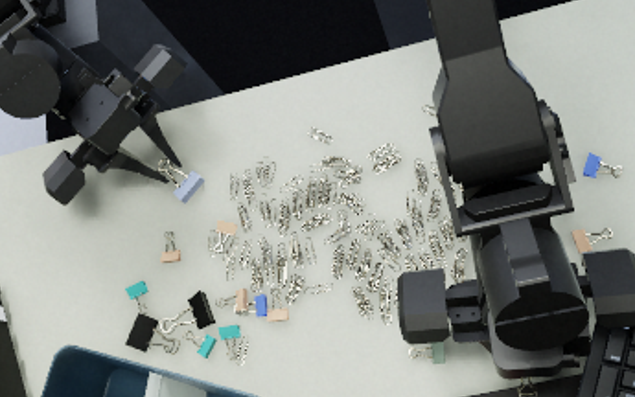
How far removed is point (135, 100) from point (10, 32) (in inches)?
4.88

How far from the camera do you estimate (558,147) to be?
492mm

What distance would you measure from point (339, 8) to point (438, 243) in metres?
1.041

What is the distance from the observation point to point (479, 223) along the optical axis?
0.507 m

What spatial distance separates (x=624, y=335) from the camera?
2.138 feet

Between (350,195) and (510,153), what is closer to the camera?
(510,153)

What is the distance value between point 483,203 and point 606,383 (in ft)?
0.779

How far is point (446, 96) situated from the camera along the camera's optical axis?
48.2 cm

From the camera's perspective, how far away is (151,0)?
5.857ft

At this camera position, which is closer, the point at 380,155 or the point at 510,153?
the point at 510,153

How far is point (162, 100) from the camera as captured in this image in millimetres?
1067

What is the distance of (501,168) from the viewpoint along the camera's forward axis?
0.494m

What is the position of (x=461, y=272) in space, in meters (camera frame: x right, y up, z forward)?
(0.131, -0.068, 0.717)

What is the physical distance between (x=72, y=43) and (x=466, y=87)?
58.3cm

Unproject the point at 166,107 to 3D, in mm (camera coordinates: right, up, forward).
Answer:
(-216, 131, 1090)

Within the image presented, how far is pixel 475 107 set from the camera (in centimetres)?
48.2
